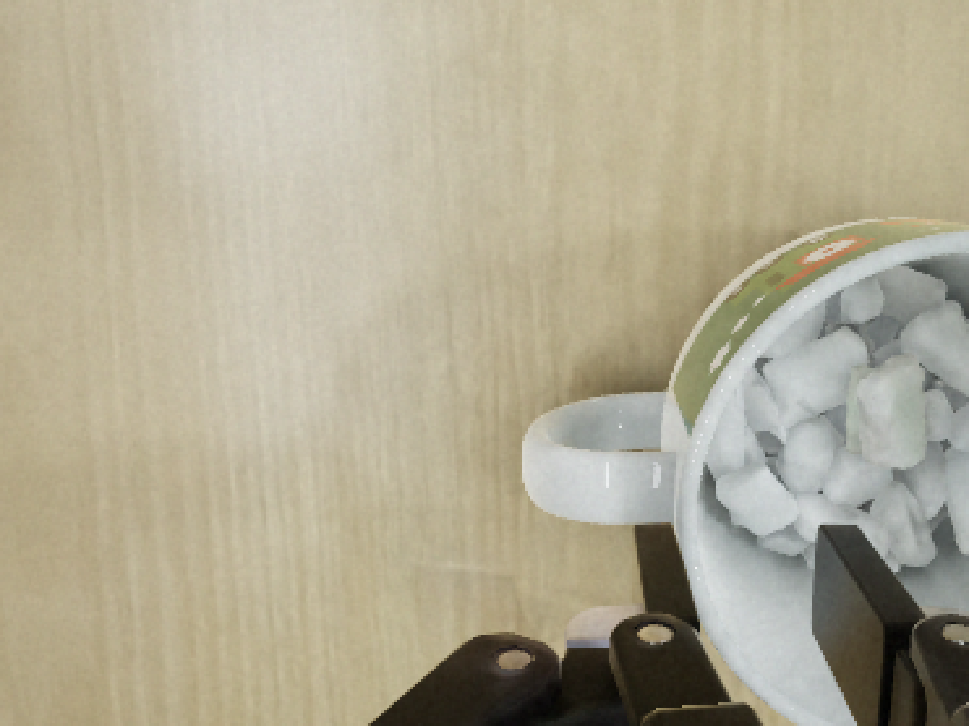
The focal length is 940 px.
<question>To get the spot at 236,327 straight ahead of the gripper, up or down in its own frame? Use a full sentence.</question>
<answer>In gripper coordinates, the vertical direction toward the spot at 236,327 is up.</answer>
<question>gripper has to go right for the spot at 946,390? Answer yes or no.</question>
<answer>yes</answer>
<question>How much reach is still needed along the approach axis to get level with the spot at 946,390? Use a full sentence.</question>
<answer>To be level with the spot at 946,390, the gripper must still advance 95 millimetres.</answer>
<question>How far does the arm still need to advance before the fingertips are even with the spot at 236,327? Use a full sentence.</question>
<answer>To be level with the spot at 236,327, the gripper must still advance 119 millimetres.</answer>
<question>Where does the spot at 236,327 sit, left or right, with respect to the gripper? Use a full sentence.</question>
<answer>To bring the tool in line with the spot at 236,327, nudge it left.</answer>
